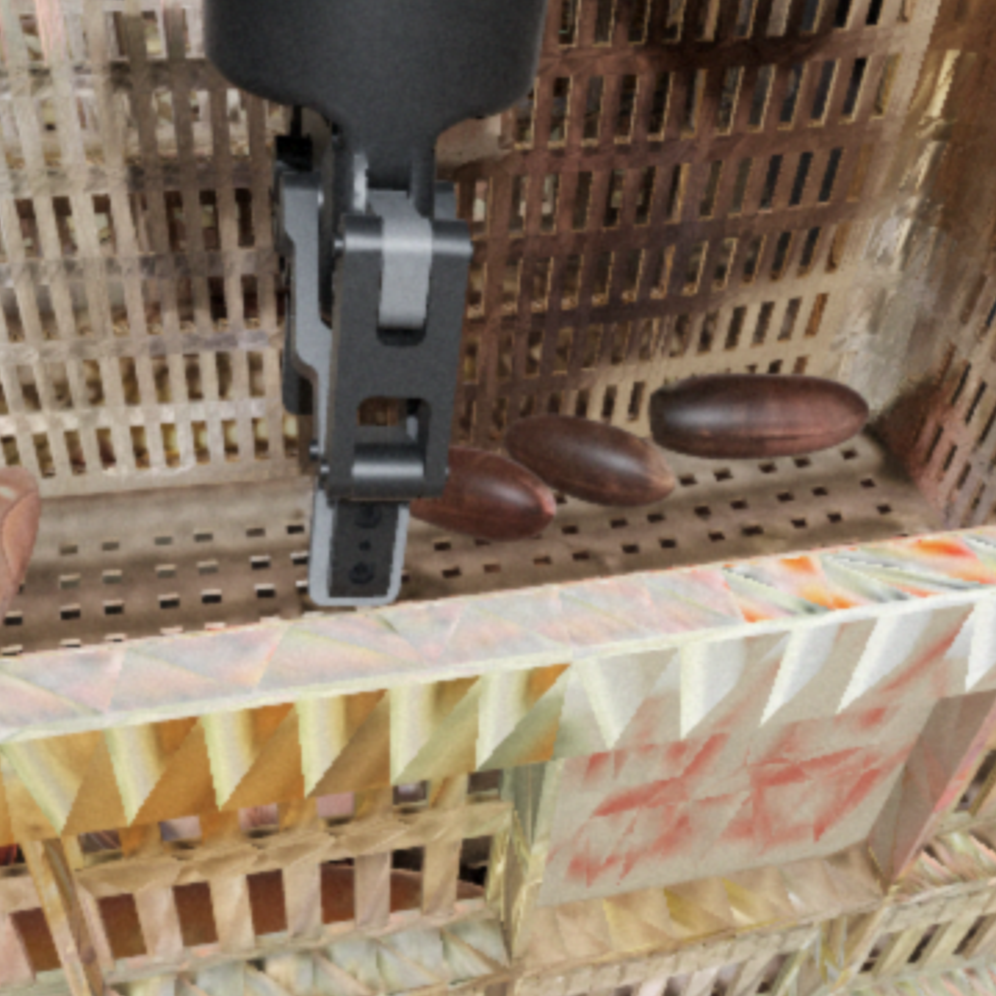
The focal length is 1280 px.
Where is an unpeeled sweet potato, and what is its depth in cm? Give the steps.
Location: (764, 430)
Opposite edges: (648, 416), (868, 416)
Apparent size = 868 - 648 = 220 px
Physical size ≈ 10.6 cm
Distance from the camera = focal length × physical size / apparent size = 1280 × 10.6 / 220 = 61.7 cm
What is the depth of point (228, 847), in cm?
23.5
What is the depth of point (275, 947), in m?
0.265
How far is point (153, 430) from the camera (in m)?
0.591
